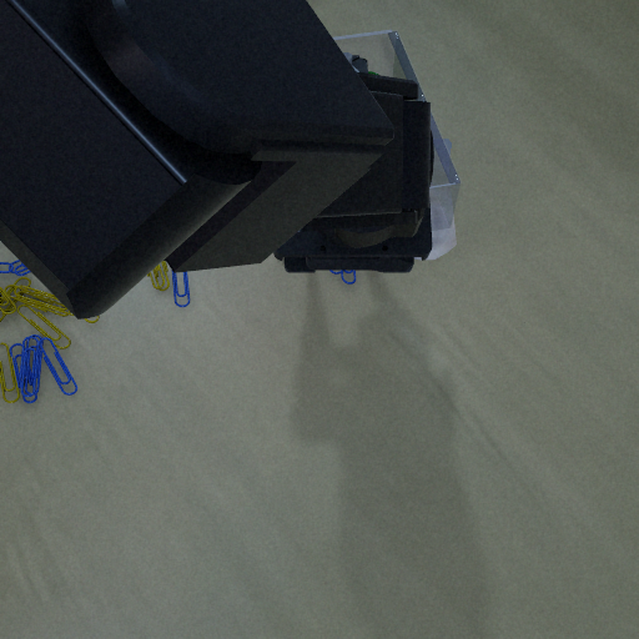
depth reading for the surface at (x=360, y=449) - 88.1 cm
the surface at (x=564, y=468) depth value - 88.0 cm
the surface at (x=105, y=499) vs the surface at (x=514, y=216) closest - The surface at (x=105, y=499)
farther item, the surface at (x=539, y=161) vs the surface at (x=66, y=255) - The surface at (x=539, y=161)
